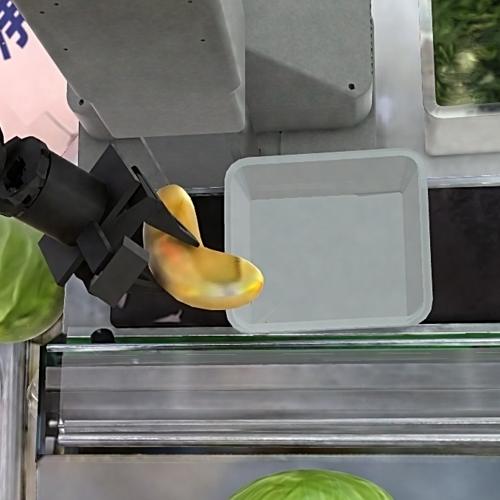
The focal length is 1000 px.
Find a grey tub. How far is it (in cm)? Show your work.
Pixel: (308, 216)
Edges: (224, 246), (429, 235)
Span in pixels = sqrt((429 - 224)^2 + (246 - 235)^2) = 205 px
Actual span: about 17.5 cm
Distance = focal length * actual span / span in pixels = 1000 * 17.5 / 205 = 85.4 cm
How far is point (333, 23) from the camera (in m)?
1.52
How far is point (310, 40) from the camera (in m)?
1.50
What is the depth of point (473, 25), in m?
1.81
